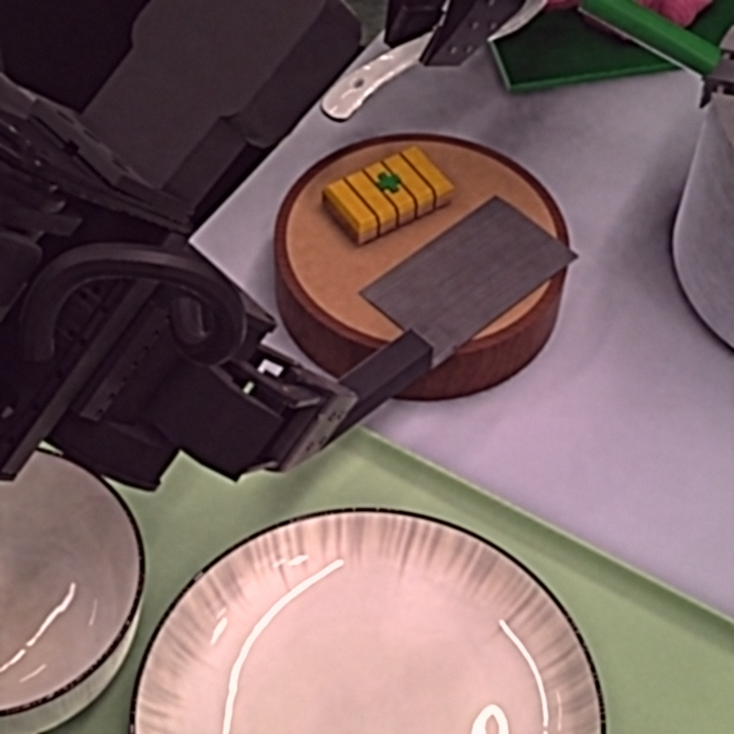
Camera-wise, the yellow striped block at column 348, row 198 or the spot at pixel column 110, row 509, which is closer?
Pretty sure it's the spot at pixel column 110, row 509.

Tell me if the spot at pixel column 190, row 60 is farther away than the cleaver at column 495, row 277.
Nope

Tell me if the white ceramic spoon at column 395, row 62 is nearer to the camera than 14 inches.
Nope

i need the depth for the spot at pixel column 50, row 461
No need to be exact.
Depth: 25 inches.

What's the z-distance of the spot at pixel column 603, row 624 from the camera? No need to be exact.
Looks like 27 inches.

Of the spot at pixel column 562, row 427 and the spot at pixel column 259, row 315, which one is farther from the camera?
Looks like the spot at pixel column 562, row 427.

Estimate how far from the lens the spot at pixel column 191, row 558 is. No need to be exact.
Estimated at 27 inches.

